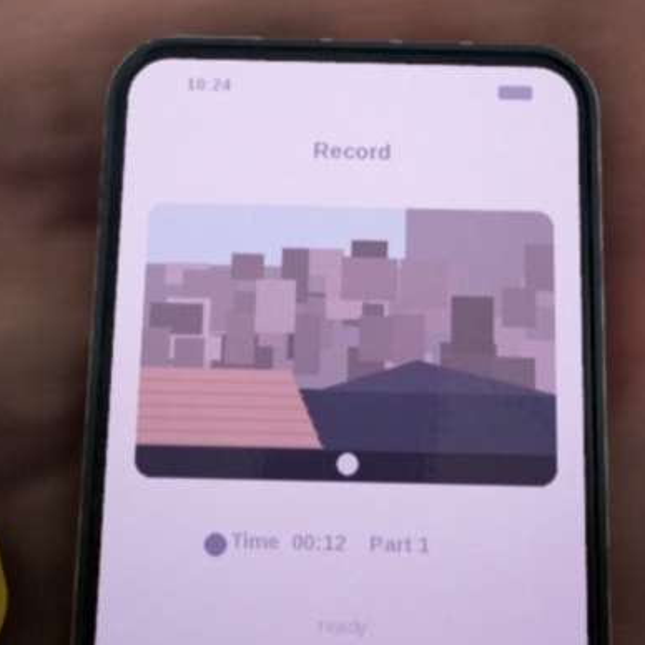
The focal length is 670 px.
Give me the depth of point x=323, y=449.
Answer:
around 9.6 cm
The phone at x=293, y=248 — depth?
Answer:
around 9.8 cm
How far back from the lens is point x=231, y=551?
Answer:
around 9.5 cm
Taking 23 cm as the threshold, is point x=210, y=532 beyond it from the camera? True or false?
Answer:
false
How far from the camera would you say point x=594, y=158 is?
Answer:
around 9.8 cm
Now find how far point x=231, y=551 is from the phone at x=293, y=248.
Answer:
around 4.4 cm
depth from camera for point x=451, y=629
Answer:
around 9.3 cm
